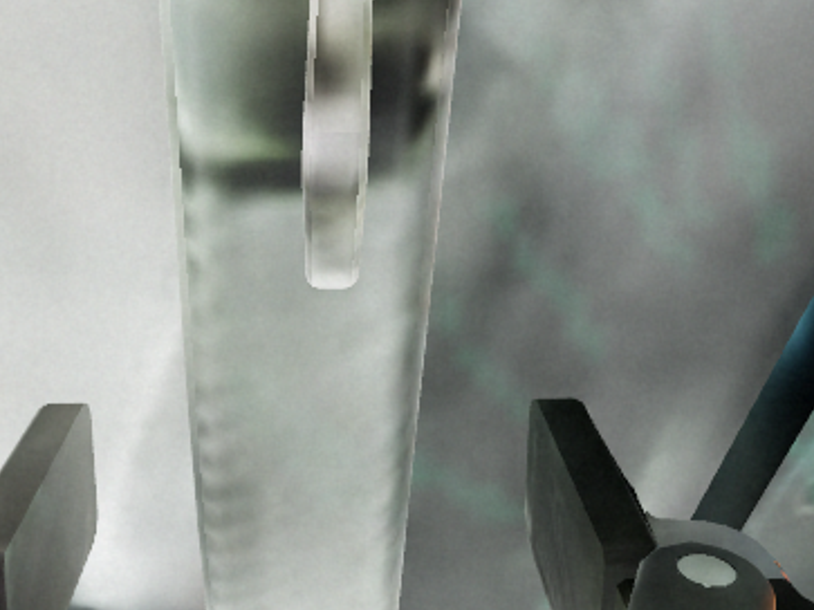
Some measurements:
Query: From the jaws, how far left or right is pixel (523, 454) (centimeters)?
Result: right: 3.5
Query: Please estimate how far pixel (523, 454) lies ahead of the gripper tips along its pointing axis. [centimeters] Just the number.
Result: 2.1
